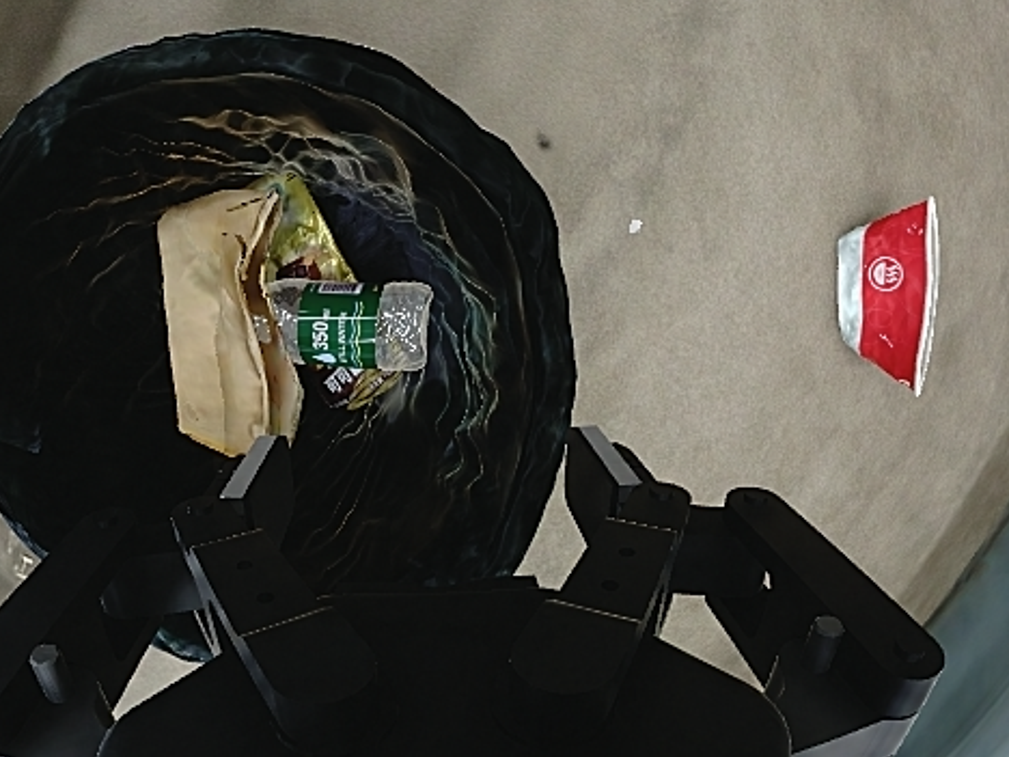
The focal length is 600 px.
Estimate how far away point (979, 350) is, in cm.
50.4
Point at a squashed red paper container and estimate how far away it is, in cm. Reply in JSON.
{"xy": [889, 309], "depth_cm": 43.9}
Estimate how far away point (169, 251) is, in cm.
32.9
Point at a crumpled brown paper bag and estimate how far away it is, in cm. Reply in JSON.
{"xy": [218, 361], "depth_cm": 35.1}
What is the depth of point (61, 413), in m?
0.271
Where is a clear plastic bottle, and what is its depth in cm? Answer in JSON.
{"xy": [348, 311], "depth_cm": 38.6}
